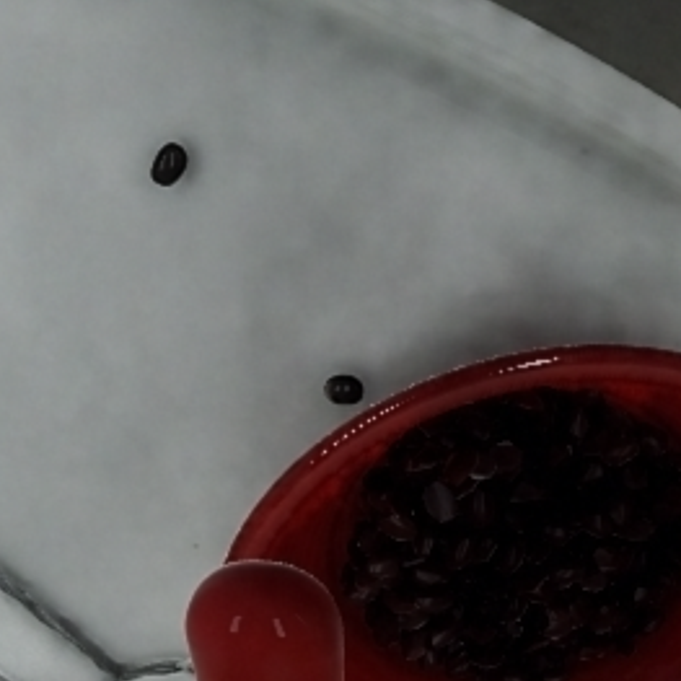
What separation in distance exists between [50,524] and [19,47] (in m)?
0.143

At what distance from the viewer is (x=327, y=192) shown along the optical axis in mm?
182

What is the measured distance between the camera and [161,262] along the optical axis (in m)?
0.191

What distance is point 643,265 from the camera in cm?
18.6

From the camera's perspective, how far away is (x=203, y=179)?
0.182 meters

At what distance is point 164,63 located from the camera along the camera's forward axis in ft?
0.560

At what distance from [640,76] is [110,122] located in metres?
0.828

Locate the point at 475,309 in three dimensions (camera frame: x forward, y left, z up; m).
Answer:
(0.193, -0.034, 0.008)

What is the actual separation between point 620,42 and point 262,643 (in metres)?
0.911

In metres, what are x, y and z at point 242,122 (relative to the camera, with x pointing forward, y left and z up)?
(0.176, 0.024, 0.052)

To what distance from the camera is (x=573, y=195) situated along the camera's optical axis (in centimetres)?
18.0

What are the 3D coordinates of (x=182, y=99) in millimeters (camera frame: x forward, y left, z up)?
(174, 38, 58)

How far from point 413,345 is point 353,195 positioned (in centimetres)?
4.2

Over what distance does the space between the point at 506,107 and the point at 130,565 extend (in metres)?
0.176

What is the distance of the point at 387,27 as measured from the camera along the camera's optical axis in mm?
154

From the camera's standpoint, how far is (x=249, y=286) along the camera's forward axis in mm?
193

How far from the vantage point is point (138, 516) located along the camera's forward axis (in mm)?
223
